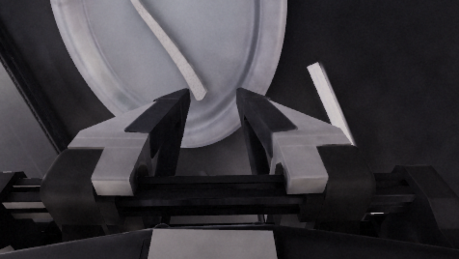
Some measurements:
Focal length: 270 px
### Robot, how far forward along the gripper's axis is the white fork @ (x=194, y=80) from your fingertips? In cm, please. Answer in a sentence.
Along the tool axis, the white fork @ (x=194, y=80) sits beyond the tool tip by 7.5 cm.

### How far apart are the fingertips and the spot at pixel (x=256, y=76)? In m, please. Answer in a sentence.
The spot at pixel (x=256, y=76) is located 0.047 m from the end effector's fingertips.

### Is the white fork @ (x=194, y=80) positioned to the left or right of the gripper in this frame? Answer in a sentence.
In this image, the white fork @ (x=194, y=80) sits on the gripper's left.

